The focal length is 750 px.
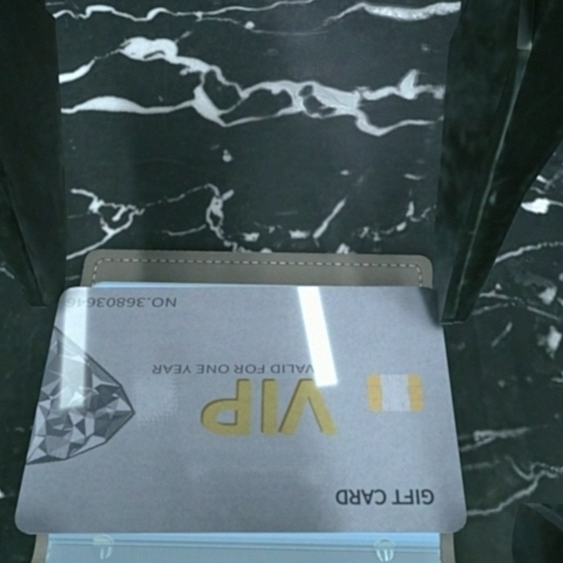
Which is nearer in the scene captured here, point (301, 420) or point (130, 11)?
point (301, 420)

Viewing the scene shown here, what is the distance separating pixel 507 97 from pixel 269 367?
0.243 ft

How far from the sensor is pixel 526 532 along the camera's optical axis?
0.126 meters

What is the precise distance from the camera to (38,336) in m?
0.221

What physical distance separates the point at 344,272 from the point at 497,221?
88 mm

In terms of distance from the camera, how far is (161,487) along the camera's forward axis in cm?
14.7

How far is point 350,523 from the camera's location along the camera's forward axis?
14.3cm

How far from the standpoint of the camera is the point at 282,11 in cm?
28.1

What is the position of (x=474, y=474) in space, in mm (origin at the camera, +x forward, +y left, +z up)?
(200, -51, -51)

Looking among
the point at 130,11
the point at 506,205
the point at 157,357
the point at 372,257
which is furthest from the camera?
the point at 130,11

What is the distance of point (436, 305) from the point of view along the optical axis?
0.166 metres

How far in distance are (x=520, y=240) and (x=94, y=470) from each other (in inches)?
5.82

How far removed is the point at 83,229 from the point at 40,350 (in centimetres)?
4.1

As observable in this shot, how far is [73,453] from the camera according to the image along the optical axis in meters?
0.151

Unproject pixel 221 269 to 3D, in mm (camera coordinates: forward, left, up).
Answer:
(226, 18, 4)

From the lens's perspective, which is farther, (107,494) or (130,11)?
(130,11)

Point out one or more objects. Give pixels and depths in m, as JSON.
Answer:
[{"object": "silver card", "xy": [178, 415], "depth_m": 0.155}]

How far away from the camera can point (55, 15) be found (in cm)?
28.1
